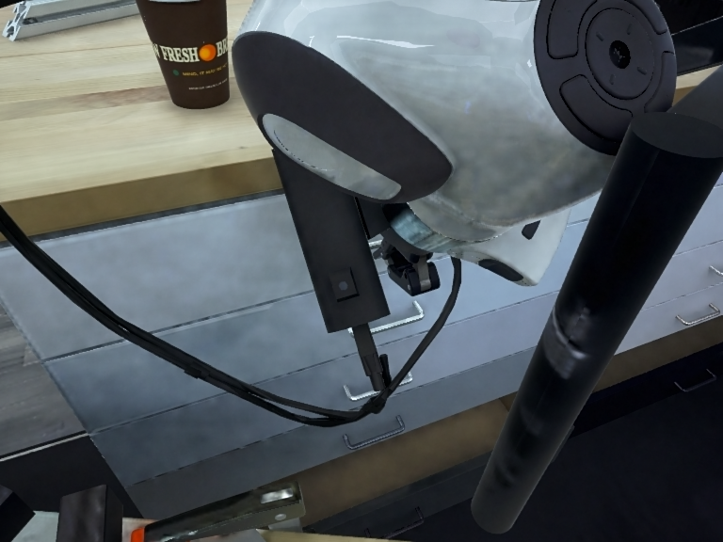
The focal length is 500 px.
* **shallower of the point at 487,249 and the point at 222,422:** The point at 487,249.
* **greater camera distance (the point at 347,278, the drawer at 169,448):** The drawer at 169,448.
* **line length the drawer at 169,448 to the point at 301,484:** 370 mm.
